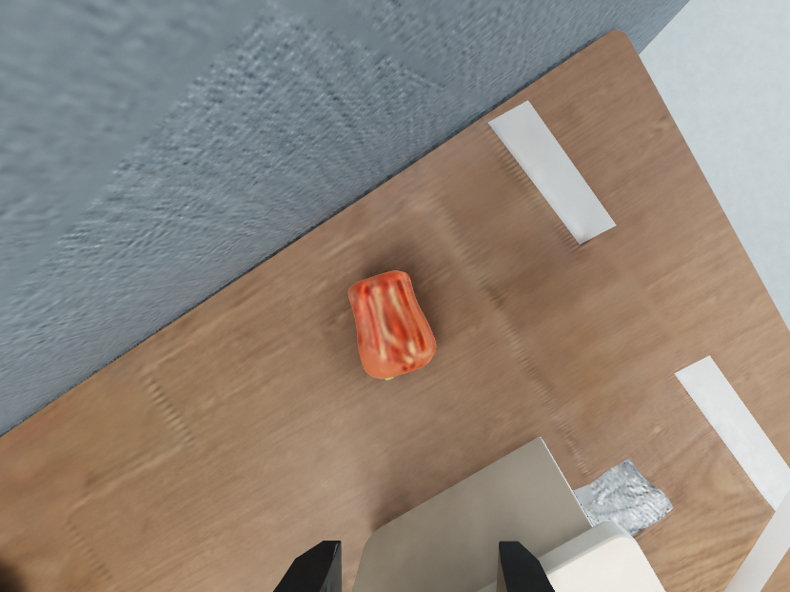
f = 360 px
[request] Shift needed to aim at the red toy bell pepper, excluding any forward motion?
[reply] left by 12 millimeters / up by 61 millimeters
[request] If the end effector should aim straight at the spot at pixel [369, 337], what in-plane move is needed?
[reply] left by 30 millimeters / up by 56 millimeters
[request] What's the move from fingertips to the spot at pixel [395, 124], per gripper axis?
[reply] left by 13 millimeters / up by 159 millimeters / forward by 72 millimeters
[request] State the lateral offset of the spot at pixel [80, 424] with respect to the gripper tips.
[reply] left by 229 millimeters
[request] Would the red toy bell pepper remain out ahead of the end effector after it moves 60 millimeters forward? Return a boolean.
[reply] true
[request] What's the forward offset of the spot at pixel [369, 337] from the fingertips along the tool axis?
[reply] 83 millimeters
[request] Along the approach direction, how far is the spot at pixel [80, 424] past the fingertips?
[reply] 116 millimeters
